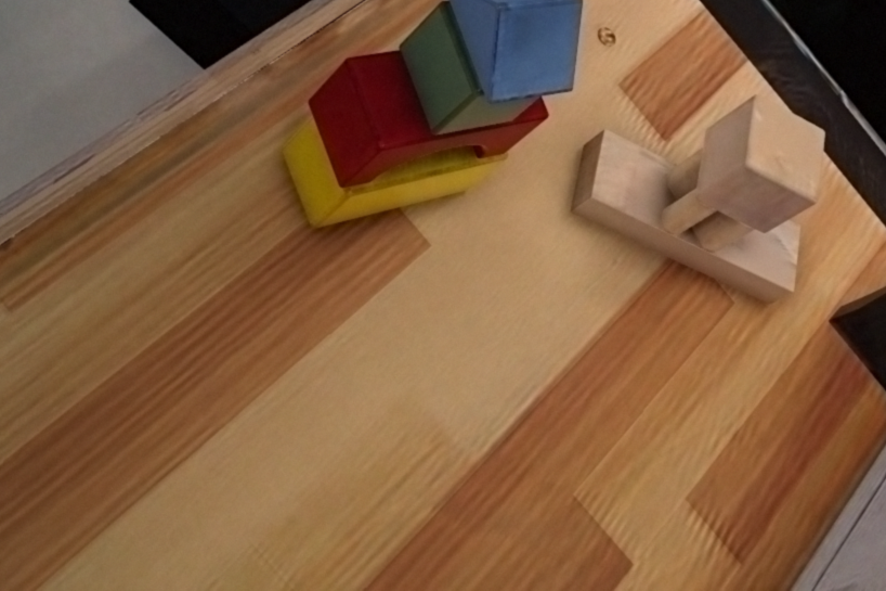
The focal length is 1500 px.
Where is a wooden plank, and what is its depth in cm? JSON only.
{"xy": [760, 268], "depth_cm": 54.4}
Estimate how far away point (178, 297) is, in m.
0.432
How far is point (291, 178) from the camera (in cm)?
46.8
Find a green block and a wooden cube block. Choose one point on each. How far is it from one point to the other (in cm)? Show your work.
Green block: pixel (424, 60), depth ≈ 42.6 cm
Wooden cube block: pixel (755, 157), depth ≈ 48.6 cm
Difference across the image ≈ 10.2 cm
Depth difference = 48.6 − 42.6 = 6.0 cm
Straight-line distance = √(difference across the image² + depth difference²) = √(10.2² + 6.0²) = 11.8 cm
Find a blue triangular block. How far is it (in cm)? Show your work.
Pixel: (524, 36)
Opposite edges: (463, 39), (580, 21)
Size in pixels = √((580 − 463)² + (39 − 21)²) = 118 px
Real size ≈ 3.3 cm
Distance = focal length × real size ÷ size in pixels = 1500 × 3.3 ÷ 118 = 41.9 cm
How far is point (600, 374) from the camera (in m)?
0.504
